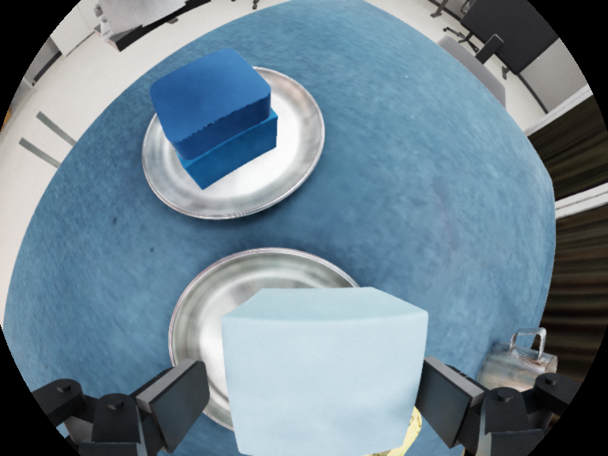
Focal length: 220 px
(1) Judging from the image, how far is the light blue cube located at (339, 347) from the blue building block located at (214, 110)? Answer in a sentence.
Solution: The 3D distance between the light blue cube located at (339, 347) and the blue building block located at (214, 110) comes to 11.4 centimetres.
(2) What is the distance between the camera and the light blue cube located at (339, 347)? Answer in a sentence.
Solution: The distance from the camera to the light blue cube located at (339, 347) is 6.1 centimetres.
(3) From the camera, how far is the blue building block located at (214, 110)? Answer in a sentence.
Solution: Looking through the camera, the blue building block located at (214, 110) is about 9.2 centimetres away.
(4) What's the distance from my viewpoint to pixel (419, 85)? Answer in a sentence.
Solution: The camera sees pixel (419, 85) at a depth of 19.9 centimetres.
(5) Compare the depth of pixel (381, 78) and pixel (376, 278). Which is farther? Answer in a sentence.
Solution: Of the pair pixel (381, 78) and pixel (376, 278), the one farther out is pixel (381, 78).
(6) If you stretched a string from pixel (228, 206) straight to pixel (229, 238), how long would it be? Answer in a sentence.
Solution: A string stretched from pixel (228, 206) to pixel (229, 238) would measure 2.1 centimetres.
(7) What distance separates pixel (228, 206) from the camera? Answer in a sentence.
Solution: The estimated depth of pixel (228, 206) from the camera is 13.8 centimetres.
